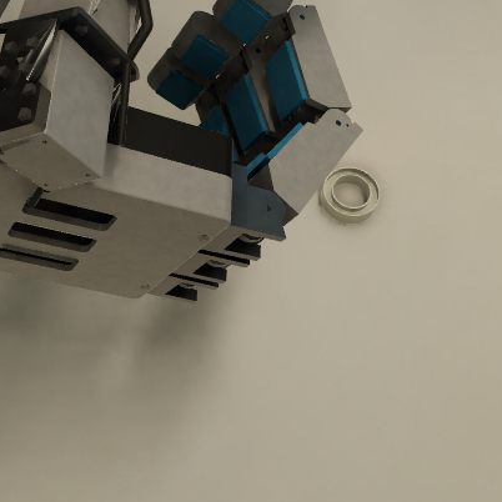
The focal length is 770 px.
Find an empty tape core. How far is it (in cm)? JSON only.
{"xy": [331, 181], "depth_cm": 54.0}
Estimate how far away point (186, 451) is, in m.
0.453
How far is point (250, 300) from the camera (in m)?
0.502
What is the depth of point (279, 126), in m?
0.370
